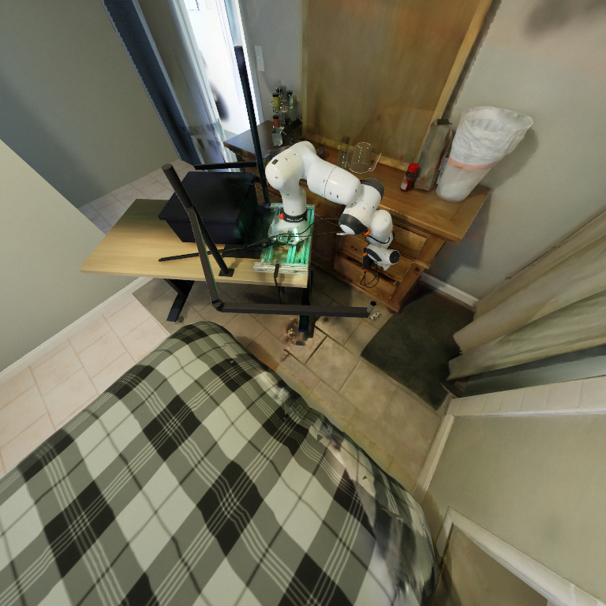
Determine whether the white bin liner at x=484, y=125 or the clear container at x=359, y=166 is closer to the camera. white bin liner
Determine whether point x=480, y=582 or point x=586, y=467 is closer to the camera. point x=586, y=467
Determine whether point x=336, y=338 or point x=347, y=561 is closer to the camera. point x=347, y=561
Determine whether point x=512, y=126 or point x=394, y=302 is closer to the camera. point x=512, y=126
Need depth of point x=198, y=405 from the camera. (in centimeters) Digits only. 74
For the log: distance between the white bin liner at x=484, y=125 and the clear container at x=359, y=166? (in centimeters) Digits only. 58
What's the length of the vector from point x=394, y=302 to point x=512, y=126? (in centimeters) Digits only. 109
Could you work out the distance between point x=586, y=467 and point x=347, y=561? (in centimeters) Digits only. 73
